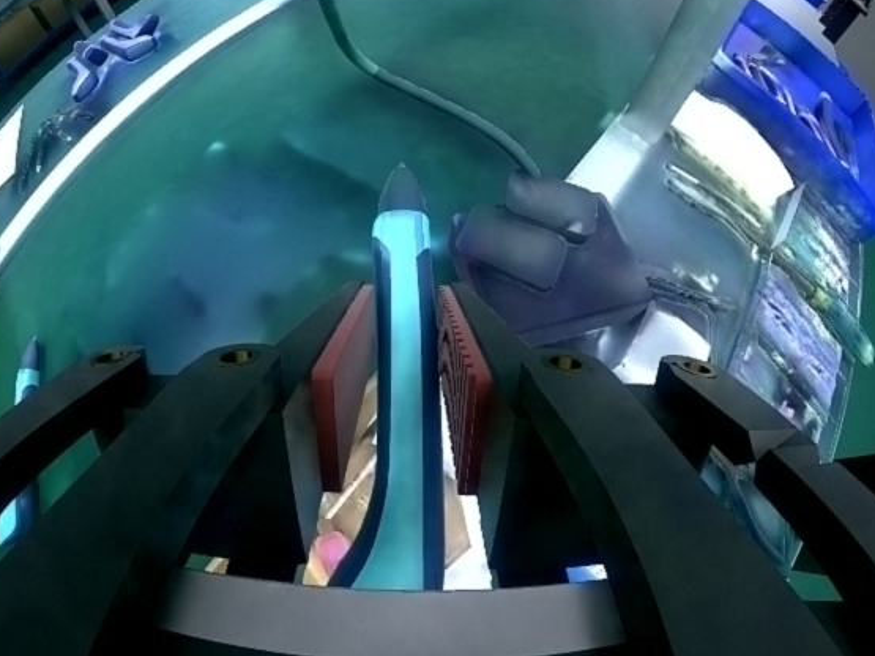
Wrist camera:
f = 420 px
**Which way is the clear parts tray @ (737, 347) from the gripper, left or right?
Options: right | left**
right

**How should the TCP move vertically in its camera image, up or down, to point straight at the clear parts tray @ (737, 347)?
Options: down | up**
down

